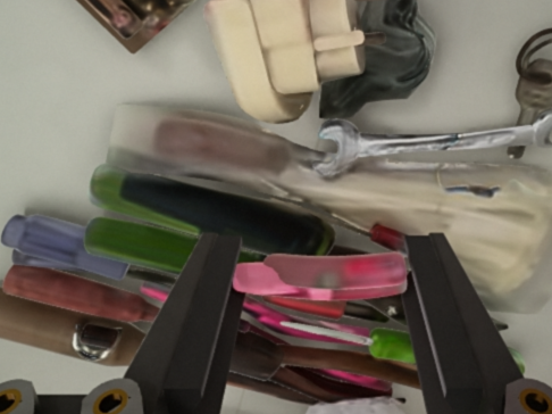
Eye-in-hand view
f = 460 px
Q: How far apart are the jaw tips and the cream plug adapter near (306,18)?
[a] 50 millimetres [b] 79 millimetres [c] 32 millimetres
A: b
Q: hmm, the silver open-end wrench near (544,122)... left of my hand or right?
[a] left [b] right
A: b
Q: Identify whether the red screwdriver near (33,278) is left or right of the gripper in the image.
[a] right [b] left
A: b
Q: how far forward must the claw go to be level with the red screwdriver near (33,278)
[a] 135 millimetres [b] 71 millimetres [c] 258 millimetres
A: b
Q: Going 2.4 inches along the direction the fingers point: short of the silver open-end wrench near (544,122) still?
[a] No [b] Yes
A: b
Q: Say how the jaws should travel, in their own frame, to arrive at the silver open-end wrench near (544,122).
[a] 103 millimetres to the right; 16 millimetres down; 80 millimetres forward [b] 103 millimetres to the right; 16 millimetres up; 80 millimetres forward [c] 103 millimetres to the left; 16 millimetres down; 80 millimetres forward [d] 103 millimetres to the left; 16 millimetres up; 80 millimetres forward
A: b
